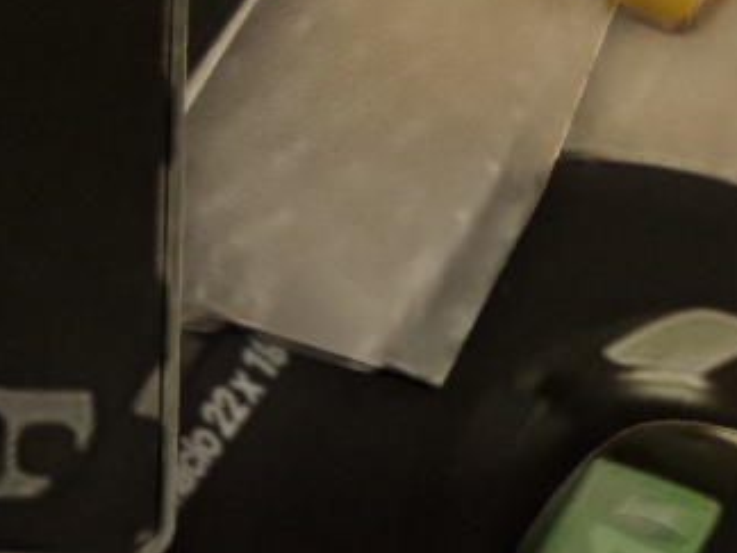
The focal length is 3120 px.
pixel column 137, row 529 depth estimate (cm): 46.4
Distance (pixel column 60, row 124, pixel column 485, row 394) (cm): 8.2
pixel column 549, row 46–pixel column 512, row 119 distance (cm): 1.8
